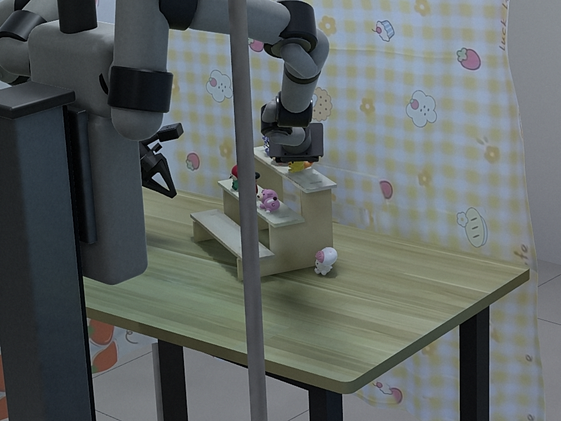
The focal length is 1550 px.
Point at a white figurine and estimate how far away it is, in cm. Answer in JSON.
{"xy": [327, 252], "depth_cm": 291.4}
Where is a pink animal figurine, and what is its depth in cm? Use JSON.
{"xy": [270, 196], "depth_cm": 296.2}
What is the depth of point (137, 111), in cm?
234.1
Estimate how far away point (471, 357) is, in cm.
288.8
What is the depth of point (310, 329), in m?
2.69
